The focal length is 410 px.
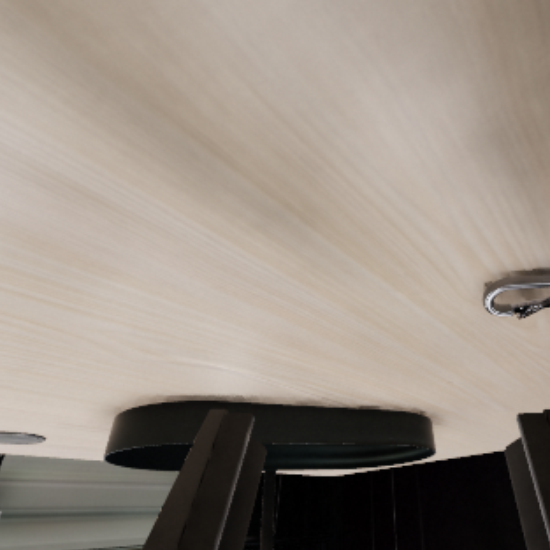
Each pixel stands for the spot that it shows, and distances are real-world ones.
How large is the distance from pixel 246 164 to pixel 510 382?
0.268 m

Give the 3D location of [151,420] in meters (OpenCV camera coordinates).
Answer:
(-0.079, 0.109, 0.324)

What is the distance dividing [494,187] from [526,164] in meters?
0.012

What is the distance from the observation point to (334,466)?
458mm

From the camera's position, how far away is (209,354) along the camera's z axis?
247 millimetres

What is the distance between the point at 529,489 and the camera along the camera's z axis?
92 mm

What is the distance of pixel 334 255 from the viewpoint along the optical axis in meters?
0.156

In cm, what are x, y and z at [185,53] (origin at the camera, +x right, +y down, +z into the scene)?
(-1.6, -4.6, 10.0)

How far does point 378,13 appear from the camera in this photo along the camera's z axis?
8.4cm

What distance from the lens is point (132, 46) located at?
0.101 m

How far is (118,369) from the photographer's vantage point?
27.4 centimetres

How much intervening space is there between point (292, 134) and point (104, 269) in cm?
9.9

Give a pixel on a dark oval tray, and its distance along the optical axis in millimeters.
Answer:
[380,433], 330 millimeters

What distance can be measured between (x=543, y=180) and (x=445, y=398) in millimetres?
252

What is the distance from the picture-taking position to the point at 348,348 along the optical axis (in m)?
0.231
